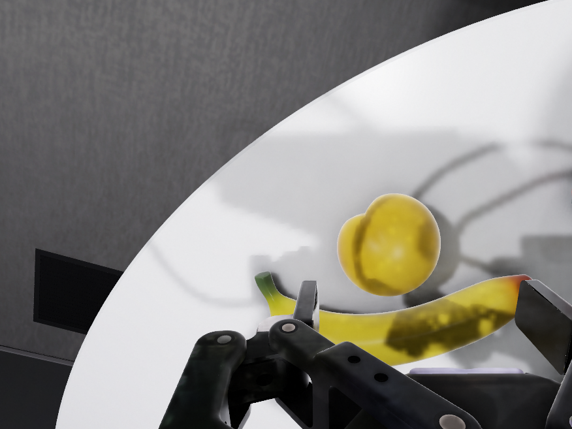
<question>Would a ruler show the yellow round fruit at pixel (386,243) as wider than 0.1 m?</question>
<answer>no</answer>
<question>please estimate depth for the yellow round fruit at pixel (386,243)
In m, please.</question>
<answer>The yellow round fruit at pixel (386,243) sits about 0.195 m away.</answer>
